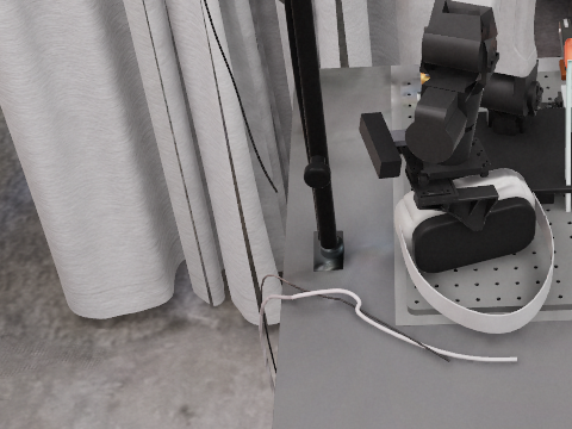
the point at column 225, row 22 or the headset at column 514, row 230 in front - The headset at column 514, row 230
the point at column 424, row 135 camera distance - 4.5 feet
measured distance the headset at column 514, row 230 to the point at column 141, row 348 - 4.9 feet
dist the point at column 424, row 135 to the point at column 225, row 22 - 3.7 feet
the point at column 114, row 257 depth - 9.2 feet
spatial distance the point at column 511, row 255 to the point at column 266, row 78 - 3.5 feet
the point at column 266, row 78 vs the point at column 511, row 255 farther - The point at column 266, row 78
